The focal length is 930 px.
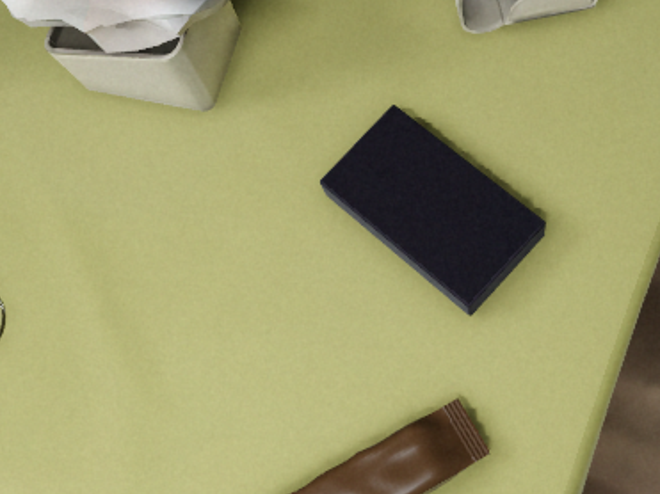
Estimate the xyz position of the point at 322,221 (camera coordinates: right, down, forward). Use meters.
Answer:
(-0.005, -0.018, 0.671)

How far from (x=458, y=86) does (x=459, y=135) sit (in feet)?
0.132

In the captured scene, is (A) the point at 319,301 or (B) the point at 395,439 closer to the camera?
(B) the point at 395,439

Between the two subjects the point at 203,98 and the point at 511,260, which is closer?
the point at 511,260

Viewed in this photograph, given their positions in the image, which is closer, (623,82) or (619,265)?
(619,265)

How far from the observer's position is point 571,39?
0.680 m

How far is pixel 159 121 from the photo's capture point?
0.724 m

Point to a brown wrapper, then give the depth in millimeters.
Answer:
(383,487), 573 millimeters

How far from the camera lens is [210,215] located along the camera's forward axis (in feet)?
2.262

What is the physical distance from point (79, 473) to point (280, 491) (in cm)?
14.4

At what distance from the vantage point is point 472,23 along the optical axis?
0.692 m

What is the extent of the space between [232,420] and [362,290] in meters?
0.126

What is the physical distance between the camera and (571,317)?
2.016 feet

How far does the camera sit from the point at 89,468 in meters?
0.645

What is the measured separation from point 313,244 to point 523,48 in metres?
0.212

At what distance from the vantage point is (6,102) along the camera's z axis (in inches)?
29.79

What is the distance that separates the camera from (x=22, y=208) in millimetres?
722

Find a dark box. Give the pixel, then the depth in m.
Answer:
(438,235), 0.623 m

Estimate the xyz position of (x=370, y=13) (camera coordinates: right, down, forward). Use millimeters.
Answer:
(32, -179, 720)
